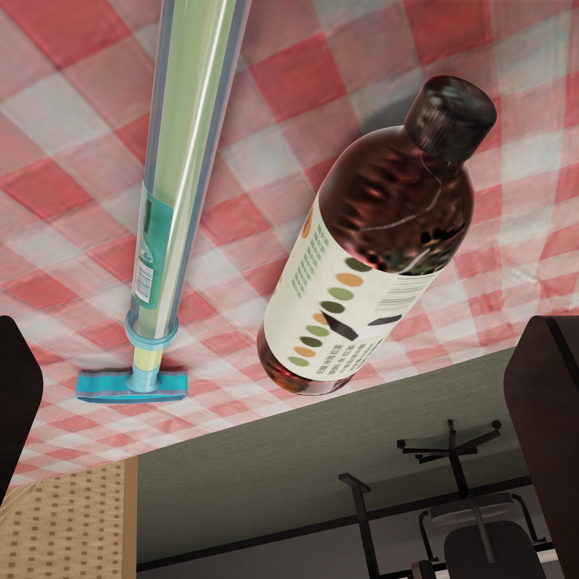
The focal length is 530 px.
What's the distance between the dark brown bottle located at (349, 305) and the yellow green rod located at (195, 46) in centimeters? Roughly 12.3 cm.
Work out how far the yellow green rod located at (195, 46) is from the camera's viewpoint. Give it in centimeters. Depth: 16.0 cm.
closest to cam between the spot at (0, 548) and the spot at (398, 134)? The nearer one is the spot at (398, 134).
